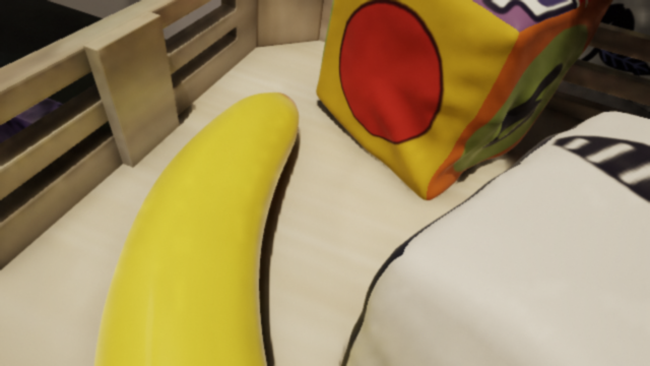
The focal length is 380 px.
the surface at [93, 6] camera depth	105.0 centimeters
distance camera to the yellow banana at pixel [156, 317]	7.3 centimeters
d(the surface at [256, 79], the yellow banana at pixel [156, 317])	15.6 centimeters
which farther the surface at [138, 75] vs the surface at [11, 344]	the surface at [138, 75]
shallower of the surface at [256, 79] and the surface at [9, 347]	the surface at [9, 347]
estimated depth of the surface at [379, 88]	15.2 centimeters
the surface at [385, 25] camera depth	13.7 centimeters
